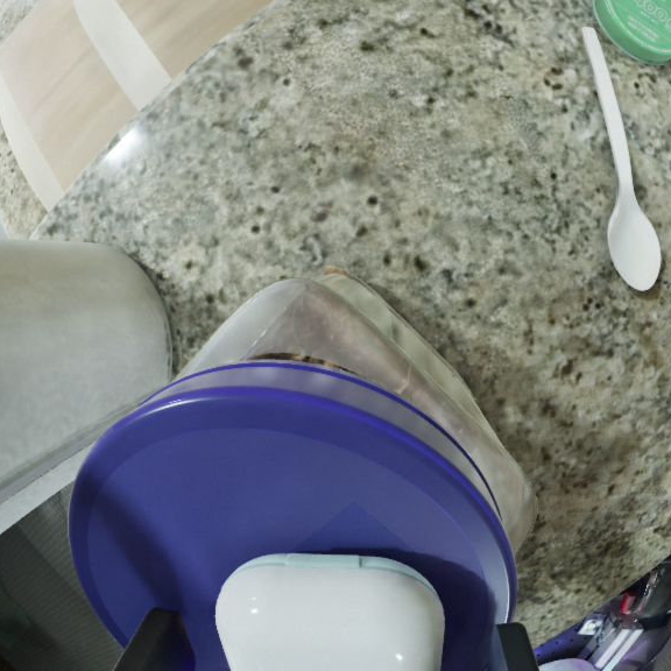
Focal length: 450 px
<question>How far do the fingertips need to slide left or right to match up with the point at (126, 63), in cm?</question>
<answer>It's 22.0 cm to the left.</answer>
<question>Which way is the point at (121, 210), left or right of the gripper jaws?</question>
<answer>That's left.</answer>
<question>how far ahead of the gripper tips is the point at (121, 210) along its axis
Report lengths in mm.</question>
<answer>The point at (121, 210) is 174 mm ahead.</answer>
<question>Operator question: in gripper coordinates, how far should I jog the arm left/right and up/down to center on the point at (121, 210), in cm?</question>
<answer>It's 15.4 cm to the left and 12.0 cm up in the gripper's frame.</answer>
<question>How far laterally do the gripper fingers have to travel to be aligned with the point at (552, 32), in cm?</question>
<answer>I'd say 11.5 cm to the right.</answer>
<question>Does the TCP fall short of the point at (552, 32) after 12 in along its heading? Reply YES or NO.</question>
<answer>NO</answer>
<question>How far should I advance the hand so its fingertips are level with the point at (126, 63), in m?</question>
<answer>0.260 m or so.</answer>
